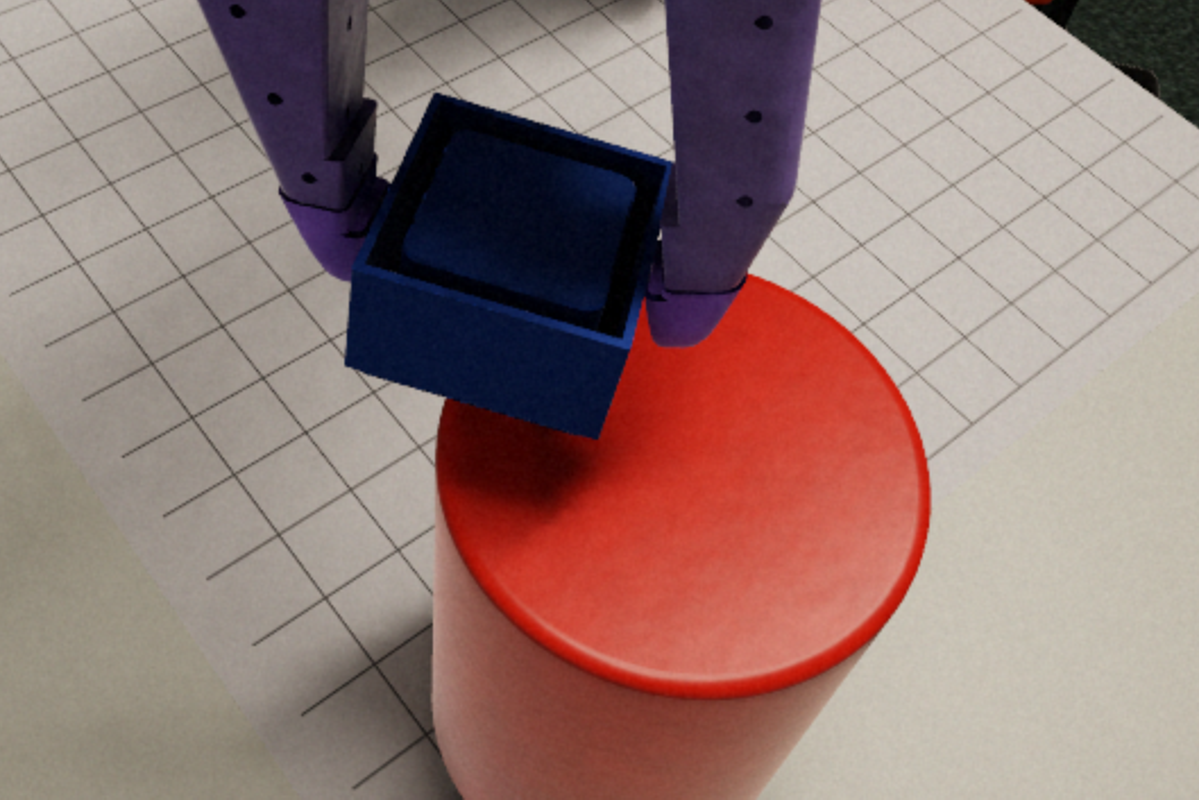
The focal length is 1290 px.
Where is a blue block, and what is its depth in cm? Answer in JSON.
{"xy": [474, 250], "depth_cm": 14.2}
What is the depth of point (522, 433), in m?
0.170
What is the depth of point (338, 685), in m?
0.246
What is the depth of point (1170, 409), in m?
0.301
